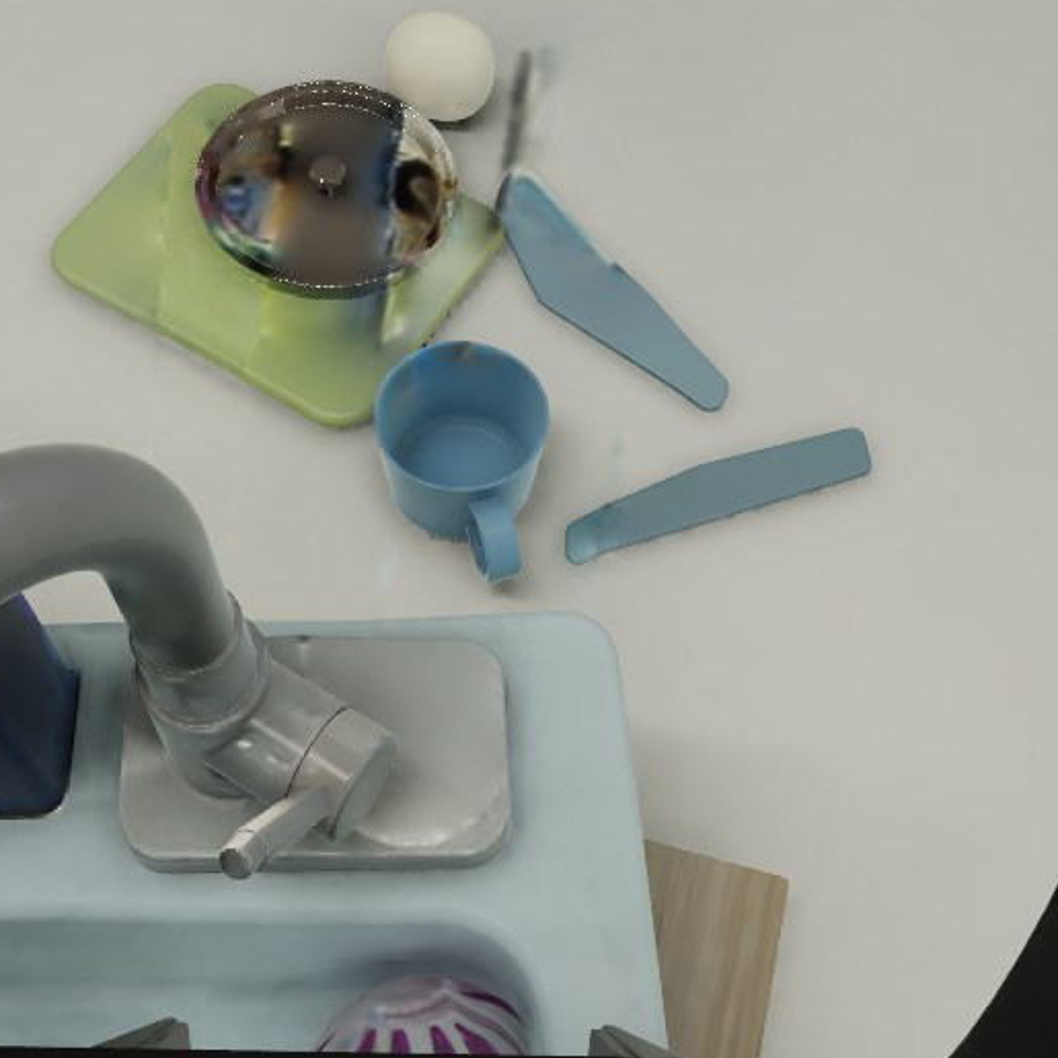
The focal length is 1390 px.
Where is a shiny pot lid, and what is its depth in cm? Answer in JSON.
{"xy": [311, 196], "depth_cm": 51.6}
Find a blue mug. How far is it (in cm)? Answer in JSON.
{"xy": [450, 440], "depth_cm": 47.9}
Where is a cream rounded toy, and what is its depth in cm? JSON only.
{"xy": [455, 56], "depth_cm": 51.2}
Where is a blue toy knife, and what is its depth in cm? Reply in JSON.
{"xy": [598, 537], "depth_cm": 45.8}
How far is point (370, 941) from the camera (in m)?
0.319
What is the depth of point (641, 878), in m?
0.307
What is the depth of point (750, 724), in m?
0.431
